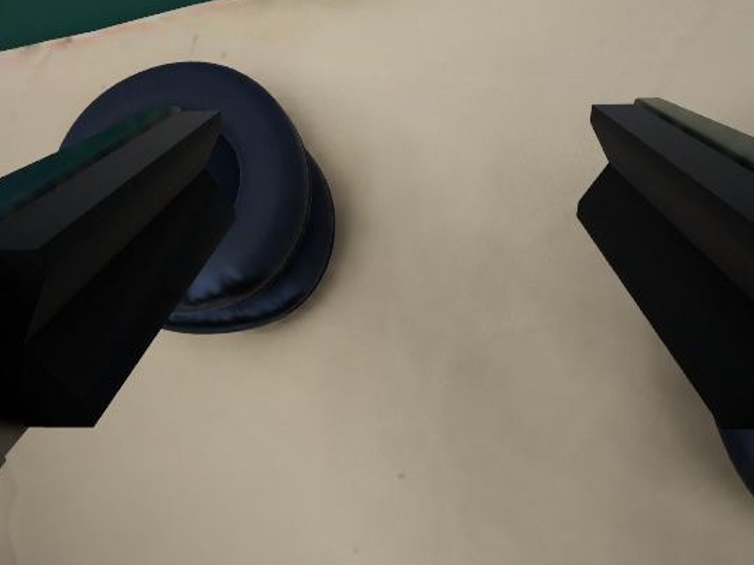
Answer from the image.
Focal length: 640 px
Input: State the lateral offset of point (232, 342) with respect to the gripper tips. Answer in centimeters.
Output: 6.5 centimetres to the left
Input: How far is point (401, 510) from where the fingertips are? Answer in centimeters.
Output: About 13.6 centimetres
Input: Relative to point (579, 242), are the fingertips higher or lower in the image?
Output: Higher
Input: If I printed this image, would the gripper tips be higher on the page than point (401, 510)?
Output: Yes
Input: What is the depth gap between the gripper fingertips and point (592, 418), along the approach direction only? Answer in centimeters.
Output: About 4.0 centimetres
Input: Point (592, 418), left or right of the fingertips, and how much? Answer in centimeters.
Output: 6.1 centimetres to the right
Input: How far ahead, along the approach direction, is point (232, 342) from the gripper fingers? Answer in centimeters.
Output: About 8.6 centimetres
